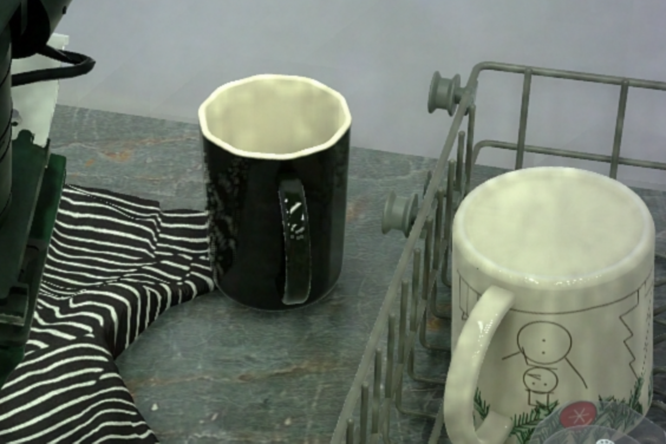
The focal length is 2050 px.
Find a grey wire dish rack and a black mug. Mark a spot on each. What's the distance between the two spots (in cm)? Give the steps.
Grey wire dish rack: pixel (455, 193), depth ≈ 119.6 cm
Black mug: pixel (273, 253), depth ≈ 115.4 cm
Gap across the image ≈ 11.2 cm
Depth gap = 119.6 - 115.4 = 4.2 cm
Total distance = √(gap across the image² + depth gap²) = √(11.2² + 4.2²) = 12.0 cm
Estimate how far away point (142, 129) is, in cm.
134.9
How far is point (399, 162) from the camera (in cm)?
131.2
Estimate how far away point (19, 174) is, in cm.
84.9
